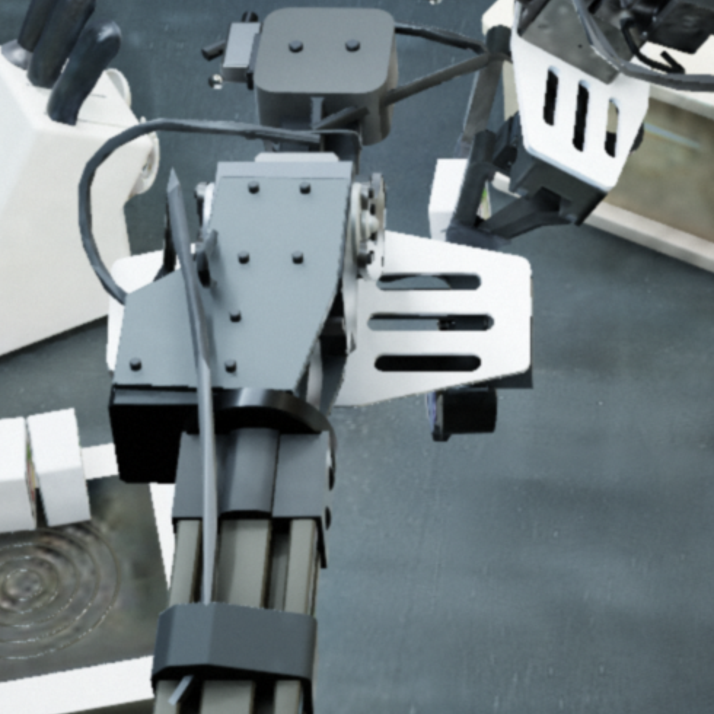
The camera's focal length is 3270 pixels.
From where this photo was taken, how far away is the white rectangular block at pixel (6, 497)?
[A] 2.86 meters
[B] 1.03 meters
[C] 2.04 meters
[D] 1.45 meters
[D] 1.45 meters
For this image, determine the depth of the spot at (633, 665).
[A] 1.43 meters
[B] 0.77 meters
[A] 1.43 meters
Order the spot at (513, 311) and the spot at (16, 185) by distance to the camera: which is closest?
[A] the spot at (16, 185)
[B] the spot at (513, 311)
[B] the spot at (513, 311)
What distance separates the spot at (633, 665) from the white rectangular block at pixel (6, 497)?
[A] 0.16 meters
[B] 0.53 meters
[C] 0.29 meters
[C] 0.29 meters
